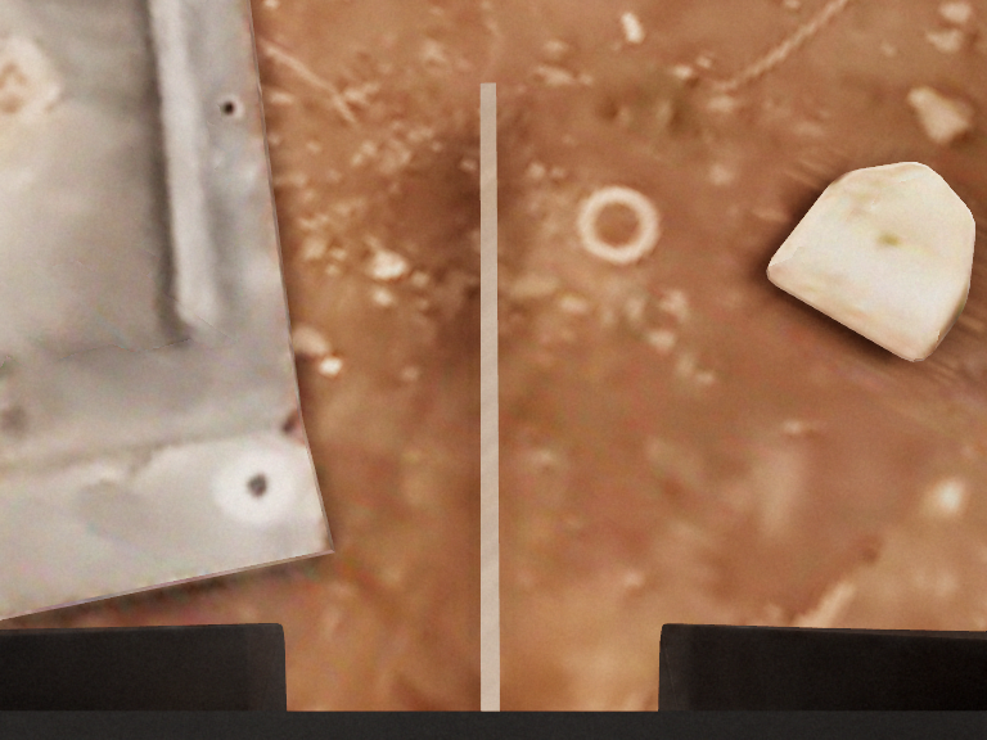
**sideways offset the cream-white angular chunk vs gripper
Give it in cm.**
right by 7.5 centimeters

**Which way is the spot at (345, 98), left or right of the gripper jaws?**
left

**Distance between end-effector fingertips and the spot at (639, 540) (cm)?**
8.2 centimeters

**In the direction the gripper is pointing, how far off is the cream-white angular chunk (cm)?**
8.7 centimeters

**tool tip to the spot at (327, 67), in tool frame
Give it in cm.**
left by 3.4 centimeters / up by 8.5 centimeters / forward by 11.7 centimeters

